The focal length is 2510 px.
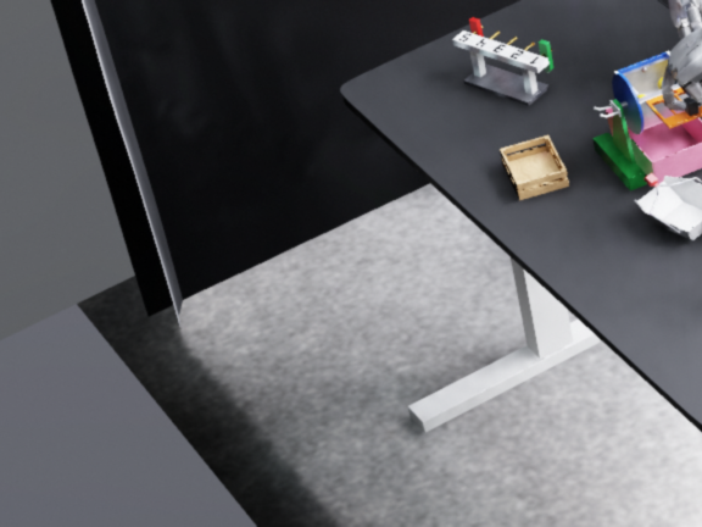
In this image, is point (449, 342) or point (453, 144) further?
point (449, 342)

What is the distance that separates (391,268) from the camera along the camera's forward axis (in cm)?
541.4

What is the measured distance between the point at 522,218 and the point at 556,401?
868 mm

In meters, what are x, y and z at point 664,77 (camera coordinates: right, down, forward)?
(0.504, -0.298, 4.020)

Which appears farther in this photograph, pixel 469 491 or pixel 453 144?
pixel 469 491

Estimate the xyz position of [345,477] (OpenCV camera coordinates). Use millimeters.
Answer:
(-11, 420, 4926)

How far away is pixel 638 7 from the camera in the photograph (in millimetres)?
4627

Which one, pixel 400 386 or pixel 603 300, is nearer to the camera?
pixel 603 300

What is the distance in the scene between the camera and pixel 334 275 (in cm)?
543.5

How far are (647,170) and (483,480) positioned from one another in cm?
89.8

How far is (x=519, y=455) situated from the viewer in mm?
4881

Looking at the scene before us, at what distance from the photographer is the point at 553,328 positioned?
5023mm

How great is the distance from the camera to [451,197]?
4297 millimetres

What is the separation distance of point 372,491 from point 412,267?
684 millimetres

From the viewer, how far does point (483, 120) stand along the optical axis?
174.82 inches

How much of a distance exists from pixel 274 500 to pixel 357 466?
0.582 ft

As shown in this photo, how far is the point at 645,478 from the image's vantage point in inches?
187.63
